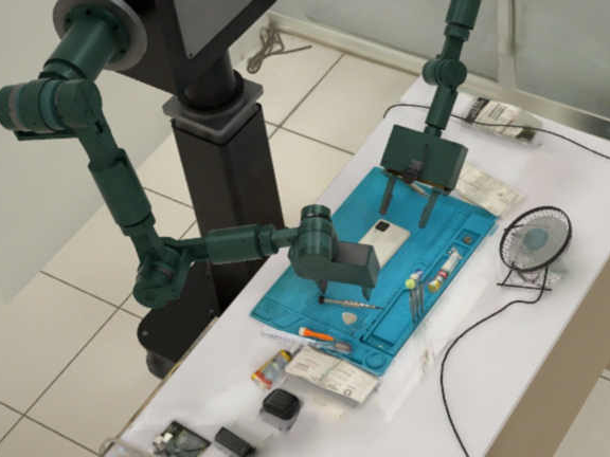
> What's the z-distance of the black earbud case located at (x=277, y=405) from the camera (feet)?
7.9
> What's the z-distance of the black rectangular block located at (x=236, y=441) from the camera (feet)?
7.9
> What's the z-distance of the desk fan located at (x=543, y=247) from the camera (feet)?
8.3
